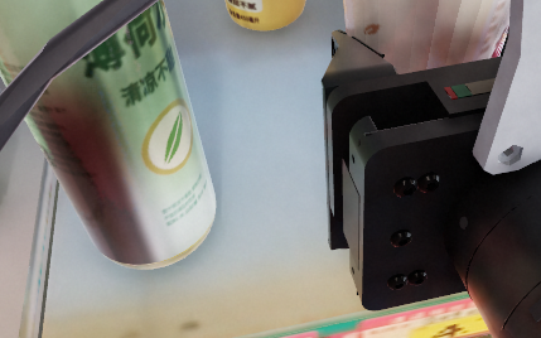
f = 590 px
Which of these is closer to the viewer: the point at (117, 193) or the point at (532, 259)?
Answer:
The point at (532, 259)
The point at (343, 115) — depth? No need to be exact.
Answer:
Roughly 0.15 m
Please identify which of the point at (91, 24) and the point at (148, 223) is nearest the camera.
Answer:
The point at (91, 24)
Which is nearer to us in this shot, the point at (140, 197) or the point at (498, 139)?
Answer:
The point at (498, 139)
